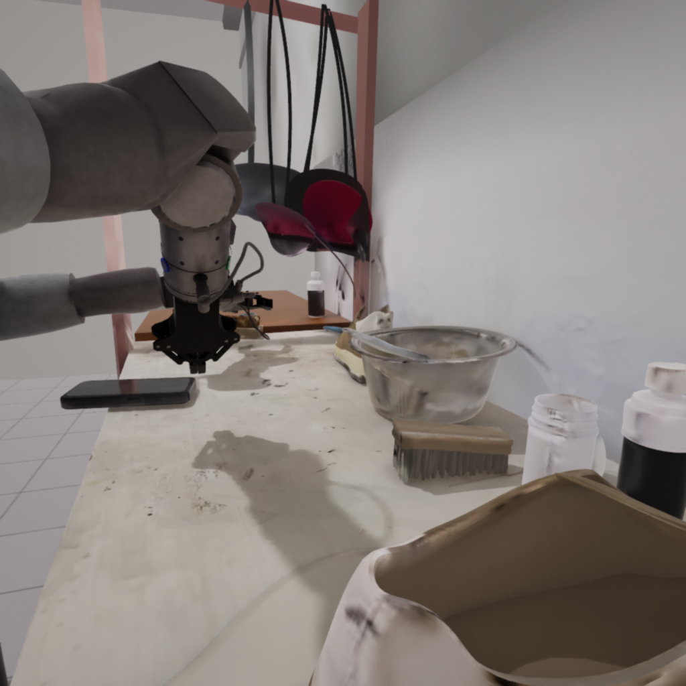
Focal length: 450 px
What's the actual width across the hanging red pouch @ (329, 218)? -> Side to side, the width of the hanging red pouch @ (329, 218) is about 11.4 cm.
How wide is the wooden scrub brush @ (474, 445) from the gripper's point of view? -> The wooden scrub brush @ (474, 445) is approximately 4.9 cm in width.
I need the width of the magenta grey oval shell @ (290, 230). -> The estimated width of the magenta grey oval shell @ (290, 230) is 8.9 cm.
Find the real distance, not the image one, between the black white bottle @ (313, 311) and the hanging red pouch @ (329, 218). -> The hanging red pouch @ (329, 218) lies at a distance from the black white bottle @ (313, 311) of about 35.9 cm.
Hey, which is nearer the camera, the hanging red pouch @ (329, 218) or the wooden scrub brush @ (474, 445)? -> Weighing the hanging red pouch @ (329, 218) against the wooden scrub brush @ (474, 445) for camera distance, the nearer is the wooden scrub brush.
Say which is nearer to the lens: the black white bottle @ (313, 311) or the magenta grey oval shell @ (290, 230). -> From the camera's viewpoint, the closer of the black white bottle @ (313, 311) and the magenta grey oval shell @ (290, 230) is the magenta grey oval shell.
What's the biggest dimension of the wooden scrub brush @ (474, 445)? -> Measured end to end, the wooden scrub brush @ (474, 445) is approximately 11.0 cm.
